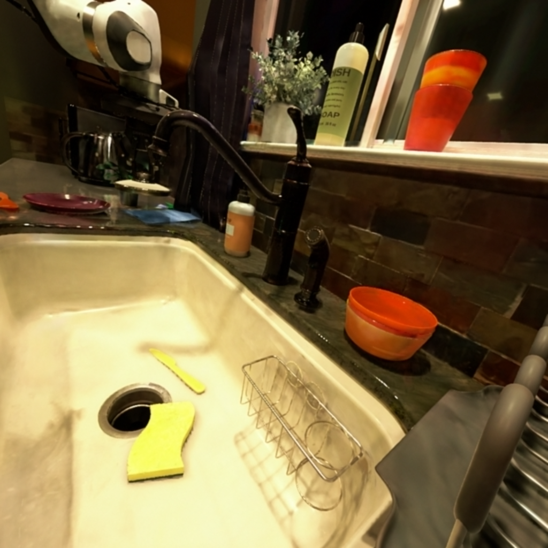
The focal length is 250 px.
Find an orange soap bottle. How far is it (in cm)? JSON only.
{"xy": [234, 241], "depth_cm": 60.1}
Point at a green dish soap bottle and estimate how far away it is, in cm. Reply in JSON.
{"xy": [333, 105], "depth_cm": 48.5}
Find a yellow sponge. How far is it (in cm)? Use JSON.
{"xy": [145, 453], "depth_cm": 35.8}
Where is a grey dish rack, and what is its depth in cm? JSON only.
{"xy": [512, 413], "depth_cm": 8.2}
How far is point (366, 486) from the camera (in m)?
0.290
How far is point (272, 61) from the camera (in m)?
0.578
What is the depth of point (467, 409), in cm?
25.3
